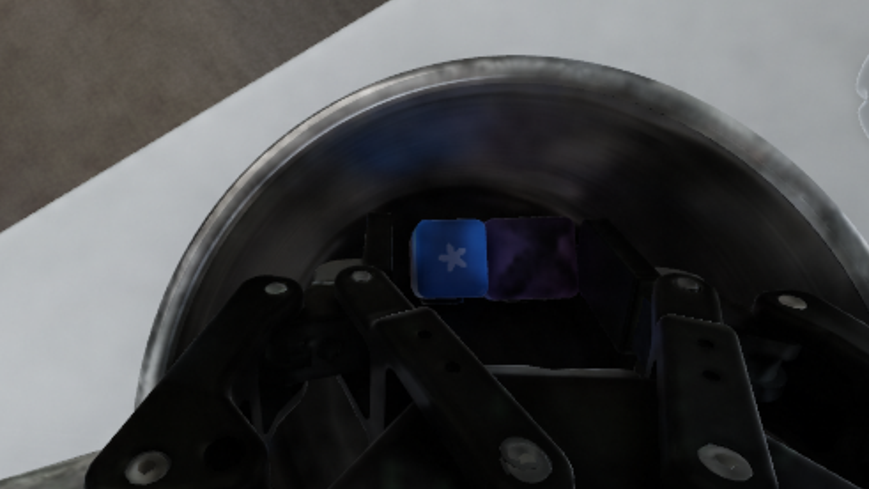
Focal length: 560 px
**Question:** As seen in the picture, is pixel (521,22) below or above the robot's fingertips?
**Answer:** above

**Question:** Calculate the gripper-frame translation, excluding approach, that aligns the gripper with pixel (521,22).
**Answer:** right 0.021m / up 0.060m

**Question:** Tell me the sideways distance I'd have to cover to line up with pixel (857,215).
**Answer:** right 0.136m

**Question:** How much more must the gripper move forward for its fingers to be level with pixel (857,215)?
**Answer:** 0.028m

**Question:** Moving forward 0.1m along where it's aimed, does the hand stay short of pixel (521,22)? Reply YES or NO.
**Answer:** NO

